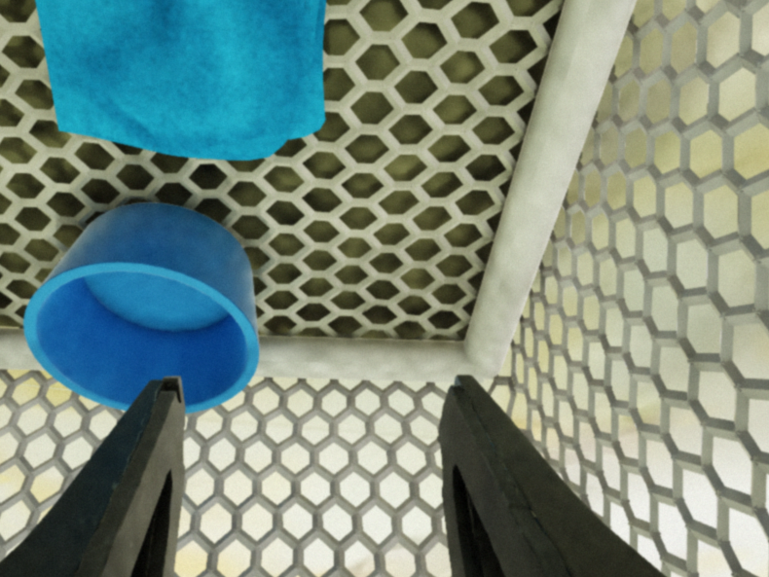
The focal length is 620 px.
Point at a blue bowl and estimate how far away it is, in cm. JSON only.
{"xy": [124, 323], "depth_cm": 36.6}
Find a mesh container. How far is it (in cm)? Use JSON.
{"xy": [457, 193], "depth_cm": 31.1}
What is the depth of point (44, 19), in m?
0.26
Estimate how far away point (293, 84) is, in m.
0.27
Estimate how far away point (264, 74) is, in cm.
26.8
